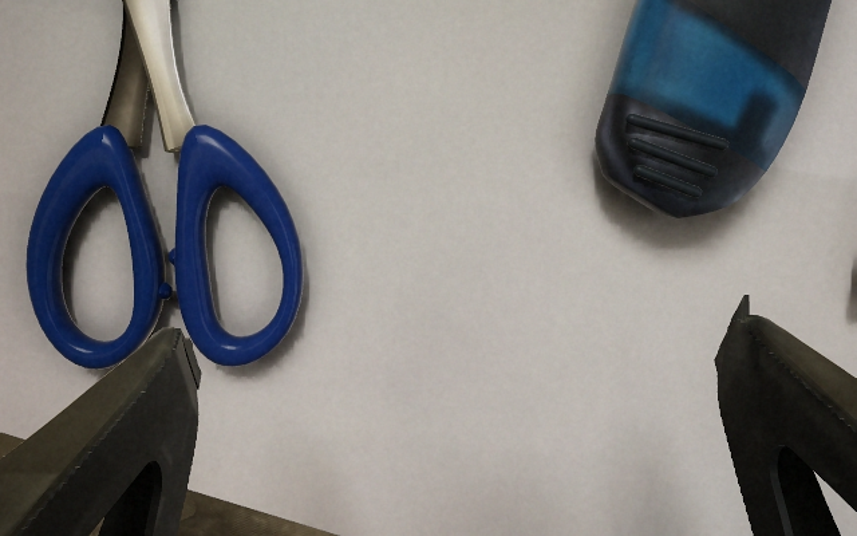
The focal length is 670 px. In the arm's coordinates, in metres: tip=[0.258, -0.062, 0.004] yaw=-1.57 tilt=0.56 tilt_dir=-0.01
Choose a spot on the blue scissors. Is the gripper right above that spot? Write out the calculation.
Blue scissors: at (70, 190)
Going straight down, the gripper lands at: (447, 273)
Gap right in the picture ≈ -0.089 m
Gap up in the picture ≈ 0.022 m
Picture right, in the arm's axes = (cos(yaw), sin(yaw)) = (cos(-1.57), sin(-1.57)) = (0.001, -1.000)
Picture up, in the arm's axes = (-sin(yaw), cos(yaw)) = (1.000, 0.001)
Move = gap right × picture right + gap up × picture up = -0.089 × (0.001, -1.000) + 0.022 × (1.000, 0.001) = (0.022, 0.089) m
New position = tip + move = (0.258, -0.062) + (0.022, 0.089) = (0.280, 0.027) m
Length of the move = √(0.022² + 0.089²) = 0.092 m
Lined up (within 0.02 m)? 0.092 ≥ 0.02, so no
